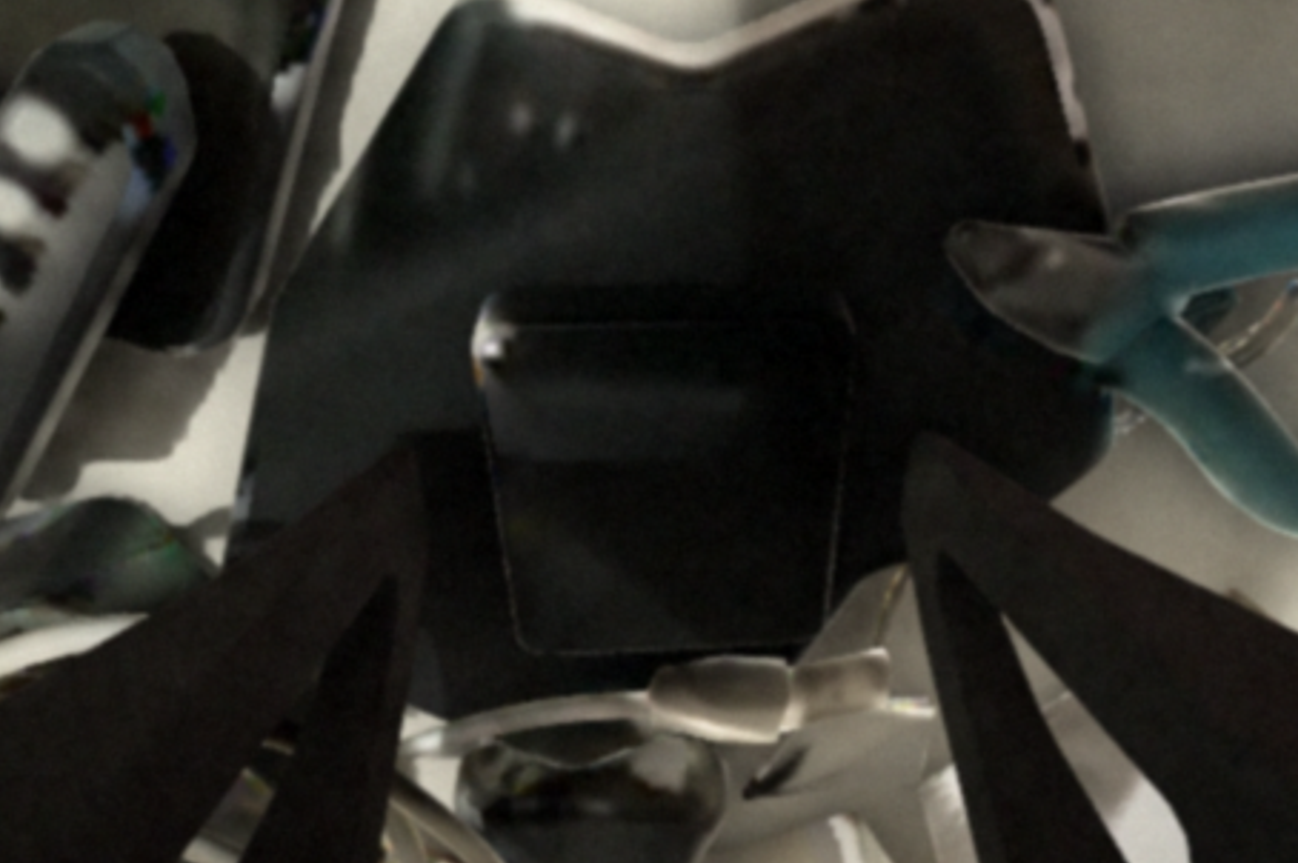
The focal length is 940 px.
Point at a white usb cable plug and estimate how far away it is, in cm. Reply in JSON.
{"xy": [693, 695], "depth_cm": 14.1}
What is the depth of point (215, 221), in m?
0.103
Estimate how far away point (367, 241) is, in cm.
10.5
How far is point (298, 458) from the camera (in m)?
0.121
